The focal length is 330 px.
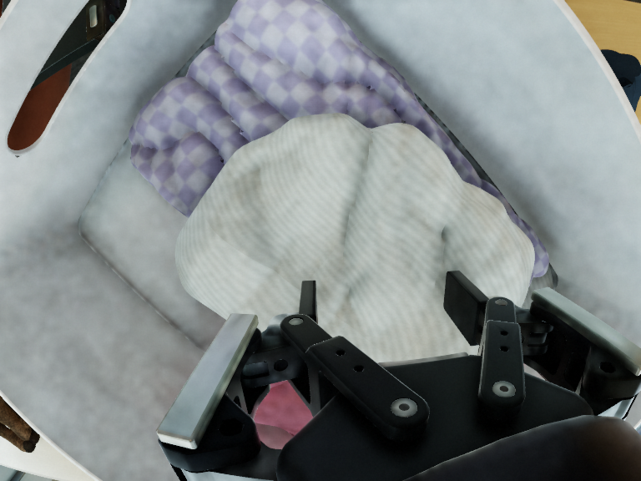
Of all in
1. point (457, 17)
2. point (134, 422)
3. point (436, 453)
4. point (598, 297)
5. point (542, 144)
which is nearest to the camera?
point (436, 453)

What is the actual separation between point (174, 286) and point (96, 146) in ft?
0.42

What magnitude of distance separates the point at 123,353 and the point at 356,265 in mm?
173

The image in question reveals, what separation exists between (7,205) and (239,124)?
157 millimetres

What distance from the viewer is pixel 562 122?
11.2cm

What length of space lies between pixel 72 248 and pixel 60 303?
0.06 m

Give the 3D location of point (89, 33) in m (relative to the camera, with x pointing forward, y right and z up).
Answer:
(0.152, -0.154, 0.138)

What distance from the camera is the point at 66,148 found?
159 millimetres

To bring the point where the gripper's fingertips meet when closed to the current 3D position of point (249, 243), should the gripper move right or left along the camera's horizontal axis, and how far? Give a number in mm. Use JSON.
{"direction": "left", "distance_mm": 66}

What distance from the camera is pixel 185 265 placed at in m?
0.17

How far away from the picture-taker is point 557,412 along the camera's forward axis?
2.37 inches

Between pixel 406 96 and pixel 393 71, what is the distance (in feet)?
0.07

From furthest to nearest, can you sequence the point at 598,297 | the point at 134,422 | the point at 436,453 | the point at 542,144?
the point at 598,297 → the point at 134,422 → the point at 542,144 → the point at 436,453

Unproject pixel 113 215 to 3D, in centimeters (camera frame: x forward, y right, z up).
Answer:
(23.7, -17.2, 2.1)

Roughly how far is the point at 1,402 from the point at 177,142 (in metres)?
0.46

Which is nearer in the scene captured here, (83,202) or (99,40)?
(99,40)

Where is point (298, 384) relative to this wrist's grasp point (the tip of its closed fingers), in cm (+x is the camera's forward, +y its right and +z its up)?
(-5.5, -3.9, -2.7)

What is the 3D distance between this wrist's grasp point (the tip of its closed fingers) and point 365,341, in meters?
0.03

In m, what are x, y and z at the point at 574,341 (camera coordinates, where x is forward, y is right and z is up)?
(0.087, 0.088, -0.035)

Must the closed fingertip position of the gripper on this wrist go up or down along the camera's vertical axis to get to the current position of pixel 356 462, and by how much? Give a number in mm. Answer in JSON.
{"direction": "down", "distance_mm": 21}

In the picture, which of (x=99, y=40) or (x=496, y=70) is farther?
(x=99, y=40)

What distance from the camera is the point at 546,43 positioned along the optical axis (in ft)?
0.28

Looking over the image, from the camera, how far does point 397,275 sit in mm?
166

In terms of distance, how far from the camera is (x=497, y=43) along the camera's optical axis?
0.11 metres

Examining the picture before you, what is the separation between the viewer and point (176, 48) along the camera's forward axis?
0.601 feet

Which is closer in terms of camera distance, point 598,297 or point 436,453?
point 436,453

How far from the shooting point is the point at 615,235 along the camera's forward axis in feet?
0.42
